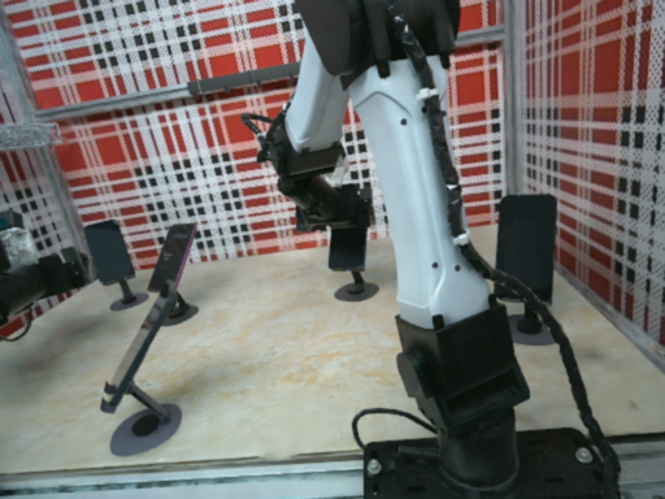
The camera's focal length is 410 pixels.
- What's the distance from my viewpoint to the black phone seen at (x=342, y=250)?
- Roughly 760 mm.
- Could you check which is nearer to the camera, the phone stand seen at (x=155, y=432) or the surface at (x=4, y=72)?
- The phone stand seen at (x=155, y=432) is nearer.
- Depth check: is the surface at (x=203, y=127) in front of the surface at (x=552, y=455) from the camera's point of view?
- no
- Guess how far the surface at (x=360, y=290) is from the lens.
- Depth: 771 mm.
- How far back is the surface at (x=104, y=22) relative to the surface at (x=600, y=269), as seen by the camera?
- Looks like 280 mm.
